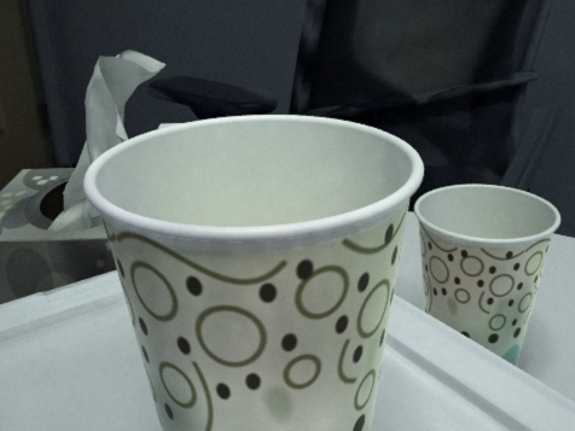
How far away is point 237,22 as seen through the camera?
2.039m

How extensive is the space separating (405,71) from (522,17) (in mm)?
239

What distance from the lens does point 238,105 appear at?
3.155 feet

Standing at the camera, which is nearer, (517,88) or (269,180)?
(269,180)

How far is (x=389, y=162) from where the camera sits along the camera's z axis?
0.202 meters

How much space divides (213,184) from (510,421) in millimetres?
136

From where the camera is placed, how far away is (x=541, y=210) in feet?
1.453

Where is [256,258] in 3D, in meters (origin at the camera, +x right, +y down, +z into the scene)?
(-0.007, 0.009, 0.152)

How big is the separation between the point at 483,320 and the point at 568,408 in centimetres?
17.3

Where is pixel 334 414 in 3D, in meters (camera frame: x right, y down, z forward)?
(0.012, 0.052, 0.184)

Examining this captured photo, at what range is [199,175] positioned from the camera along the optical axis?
22.3 cm

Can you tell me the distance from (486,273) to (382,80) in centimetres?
62.6

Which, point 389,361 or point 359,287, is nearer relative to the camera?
point 359,287

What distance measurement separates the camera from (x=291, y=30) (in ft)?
6.376

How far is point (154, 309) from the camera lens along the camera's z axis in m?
0.170

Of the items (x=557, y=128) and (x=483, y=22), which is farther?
(x=557, y=128)

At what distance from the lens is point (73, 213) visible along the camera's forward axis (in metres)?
0.442

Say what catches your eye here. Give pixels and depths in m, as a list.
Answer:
- paper cup (248, 395): 0.173 m
